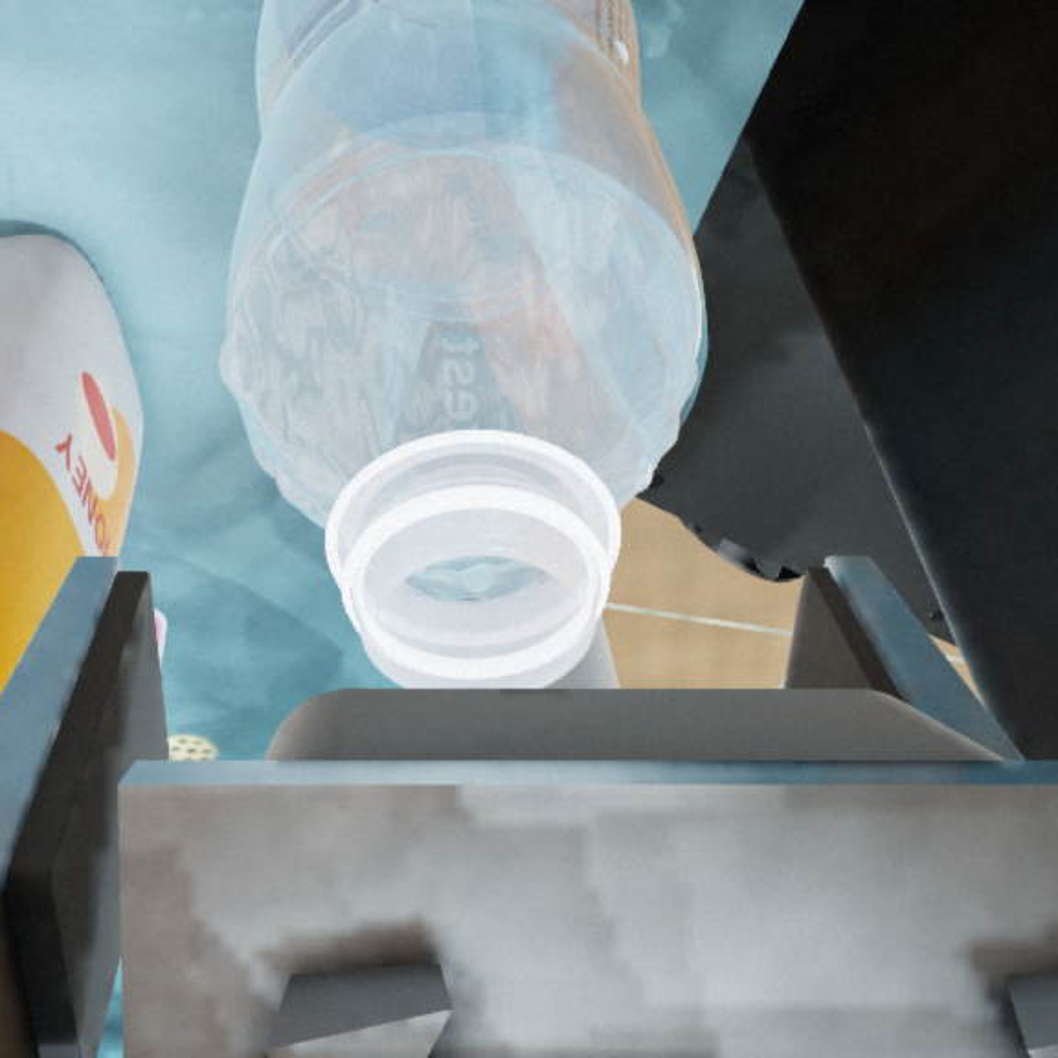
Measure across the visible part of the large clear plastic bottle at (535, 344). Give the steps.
True size ~ 7.4 cm
Opposite edges: (222, 344), (707, 344)
Size in pixels = 707 - 222 = 485 px
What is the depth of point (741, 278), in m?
0.620
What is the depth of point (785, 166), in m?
0.480
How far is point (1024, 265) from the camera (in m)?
0.350
